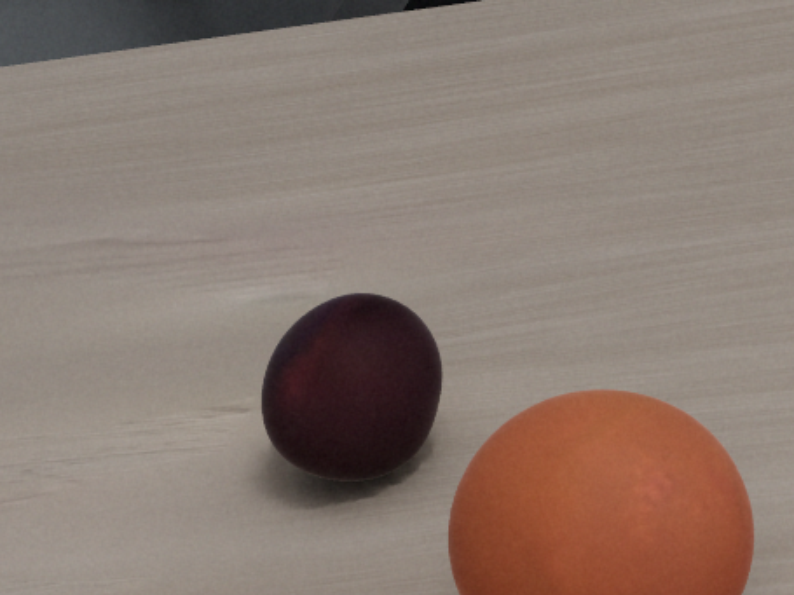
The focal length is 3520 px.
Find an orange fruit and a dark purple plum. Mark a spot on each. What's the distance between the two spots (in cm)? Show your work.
Orange fruit: pixel (568, 567), depth ~ 84.0 cm
Dark purple plum: pixel (327, 388), depth ~ 97.4 cm
Difference across the image ~ 7.5 cm
Depth difference = 97.4 - 84.0 = 13.4 cm
Distance = sqrt(difference across the image**2 + depth difference**2) = sqrt(7.5**2 + 13.4**2) = 15.4 cm
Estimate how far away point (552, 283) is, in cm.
108.6
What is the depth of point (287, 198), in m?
1.192
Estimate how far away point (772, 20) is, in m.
1.225
